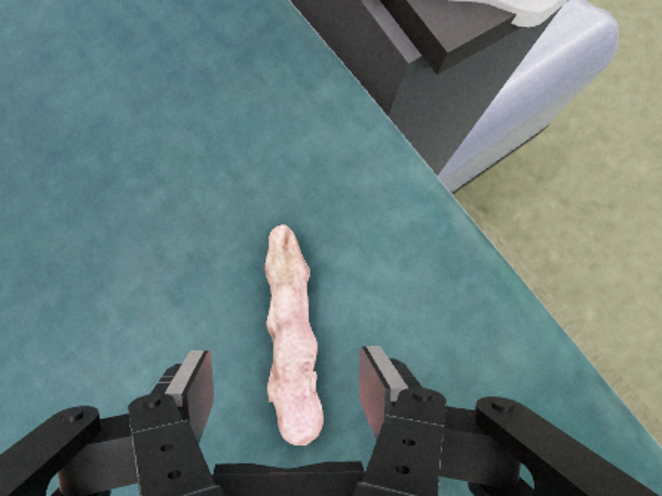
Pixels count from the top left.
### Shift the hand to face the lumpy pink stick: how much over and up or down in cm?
right by 0.1, up by 1.5

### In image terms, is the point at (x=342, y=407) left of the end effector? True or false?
false

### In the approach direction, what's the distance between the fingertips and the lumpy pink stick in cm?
5.1

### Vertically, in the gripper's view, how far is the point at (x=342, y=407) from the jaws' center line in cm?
down by 3.9

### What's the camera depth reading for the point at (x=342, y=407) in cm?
20.8

